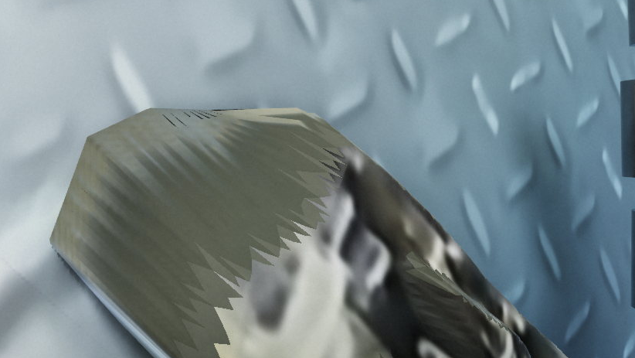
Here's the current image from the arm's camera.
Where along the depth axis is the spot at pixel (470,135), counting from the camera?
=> 0.224 meters
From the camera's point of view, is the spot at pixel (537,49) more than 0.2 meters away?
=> yes
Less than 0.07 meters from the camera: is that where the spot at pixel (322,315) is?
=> no
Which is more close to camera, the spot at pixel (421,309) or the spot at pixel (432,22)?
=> the spot at pixel (421,309)
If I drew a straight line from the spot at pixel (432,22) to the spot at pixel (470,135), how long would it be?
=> 0.042 meters
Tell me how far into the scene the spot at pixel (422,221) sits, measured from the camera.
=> 0.156 meters
